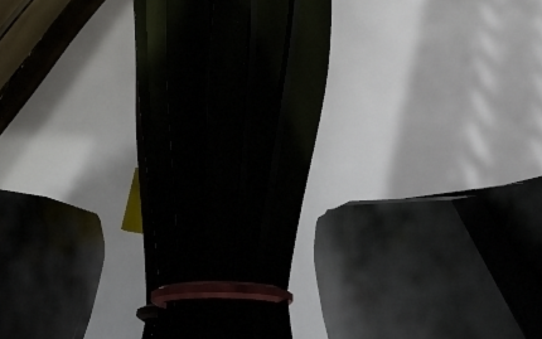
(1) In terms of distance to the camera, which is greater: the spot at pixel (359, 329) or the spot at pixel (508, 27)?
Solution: the spot at pixel (508, 27)
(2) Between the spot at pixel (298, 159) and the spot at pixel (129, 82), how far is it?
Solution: 7 cm
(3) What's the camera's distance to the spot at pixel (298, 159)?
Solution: 10 cm
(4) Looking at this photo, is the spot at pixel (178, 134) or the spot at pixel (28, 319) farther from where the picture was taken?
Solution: the spot at pixel (178, 134)
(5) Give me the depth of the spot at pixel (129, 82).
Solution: 15 cm
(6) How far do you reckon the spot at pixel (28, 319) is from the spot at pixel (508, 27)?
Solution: 16 cm
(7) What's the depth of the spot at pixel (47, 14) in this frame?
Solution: 14 cm
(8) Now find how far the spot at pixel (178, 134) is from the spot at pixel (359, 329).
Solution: 5 cm
